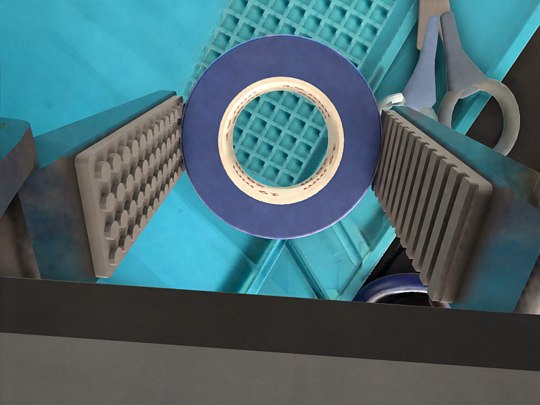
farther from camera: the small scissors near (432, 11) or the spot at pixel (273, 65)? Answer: the small scissors near (432, 11)
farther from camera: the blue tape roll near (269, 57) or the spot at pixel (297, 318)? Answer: the blue tape roll near (269, 57)
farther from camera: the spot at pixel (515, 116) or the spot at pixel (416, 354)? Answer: the spot at pixel (515, 116)
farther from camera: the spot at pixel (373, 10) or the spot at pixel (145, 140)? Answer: the spot at pixel (373, 10)
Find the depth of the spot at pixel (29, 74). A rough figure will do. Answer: around 17 cm
